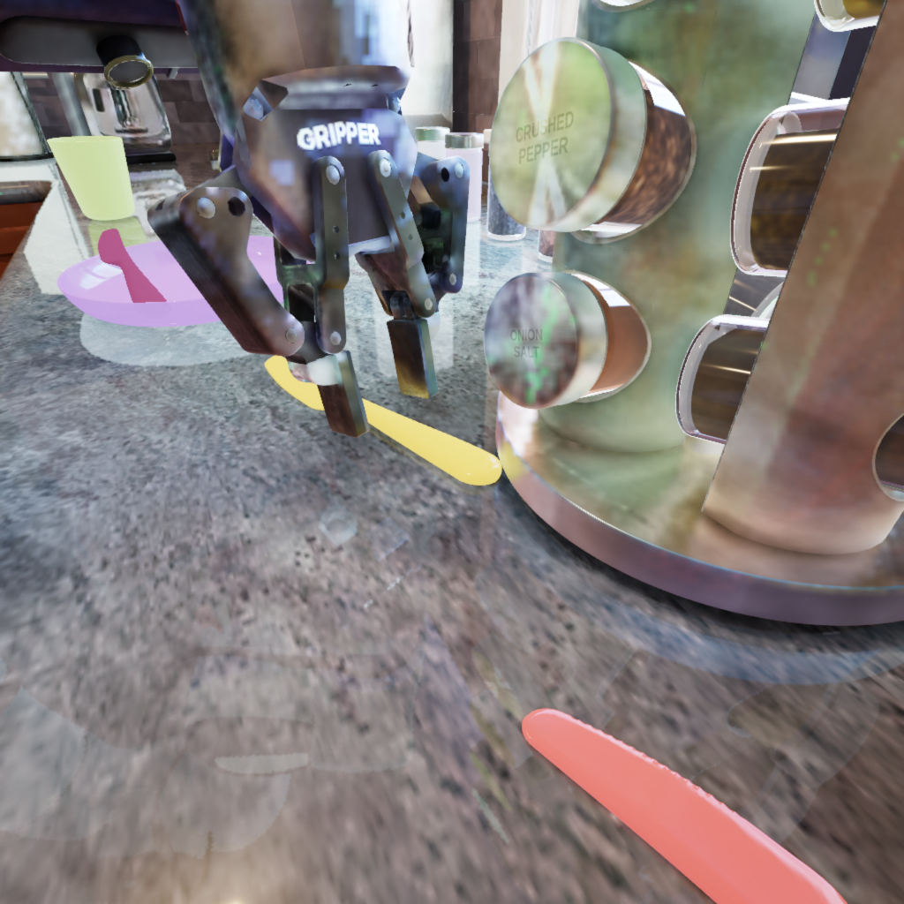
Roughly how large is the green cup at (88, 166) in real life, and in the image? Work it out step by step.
Real size ≈ 10.5 cm
Opposite edges: (83, 135), (99, 219)
Size in the image = √((99 - 83)² + (219 - 135)²) = 86 px
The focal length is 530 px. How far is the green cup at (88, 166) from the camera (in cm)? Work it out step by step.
Depth = focal length × real size / size in the image = 530 × 10.5 / 86 = 64.7 cm
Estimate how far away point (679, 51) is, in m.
0.133
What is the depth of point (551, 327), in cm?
16.5
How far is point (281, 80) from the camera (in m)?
0.164
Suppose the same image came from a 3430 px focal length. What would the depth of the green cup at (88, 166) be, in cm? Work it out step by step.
Depth = focal length × real size / size in the image = 3430 × 10.5 / 86 = 418.8 cm
